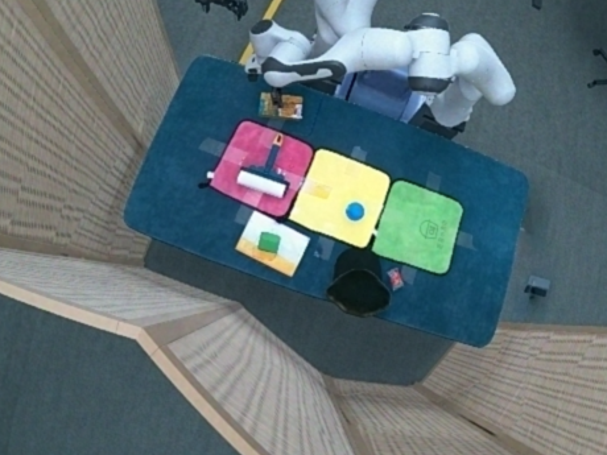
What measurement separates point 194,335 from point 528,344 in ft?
4.506

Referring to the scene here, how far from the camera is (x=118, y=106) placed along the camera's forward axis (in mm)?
1230

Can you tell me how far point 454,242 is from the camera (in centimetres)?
147.0

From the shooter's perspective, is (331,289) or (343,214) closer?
(331,289)

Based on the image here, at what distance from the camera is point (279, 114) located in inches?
57.81

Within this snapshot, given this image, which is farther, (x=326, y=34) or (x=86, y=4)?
(x=326, y=34)

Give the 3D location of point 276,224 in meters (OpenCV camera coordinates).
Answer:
(-0.090, -0.009, 1.425)

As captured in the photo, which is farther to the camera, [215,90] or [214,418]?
[215,90]

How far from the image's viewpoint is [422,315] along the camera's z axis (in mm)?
1421

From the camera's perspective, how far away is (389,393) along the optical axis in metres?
1.805

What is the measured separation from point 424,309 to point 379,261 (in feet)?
0.760

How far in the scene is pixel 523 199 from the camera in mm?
1526

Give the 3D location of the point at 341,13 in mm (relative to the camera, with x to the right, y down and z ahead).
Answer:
(106, -623, 1143)

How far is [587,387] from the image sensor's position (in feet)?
3.280

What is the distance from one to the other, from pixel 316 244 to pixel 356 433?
62.3cm

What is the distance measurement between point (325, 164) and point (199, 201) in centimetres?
44.9

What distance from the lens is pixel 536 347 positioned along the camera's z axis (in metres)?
1.414
